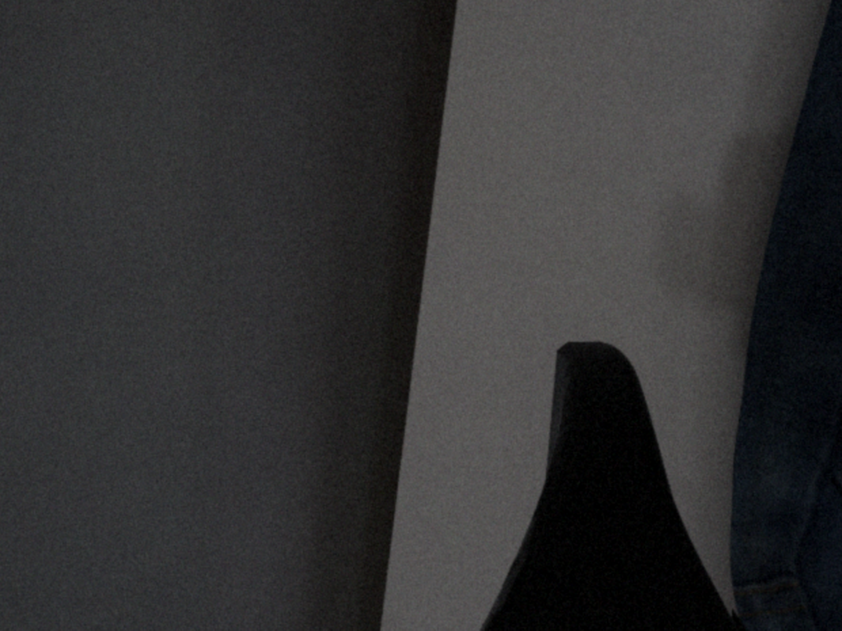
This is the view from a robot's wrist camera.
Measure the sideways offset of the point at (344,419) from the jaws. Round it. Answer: Left: 3 inches.
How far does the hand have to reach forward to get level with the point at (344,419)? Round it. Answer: 7 inches.
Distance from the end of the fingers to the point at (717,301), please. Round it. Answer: 4 inches.
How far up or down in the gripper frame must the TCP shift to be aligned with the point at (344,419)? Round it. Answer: Down: 5 inches.
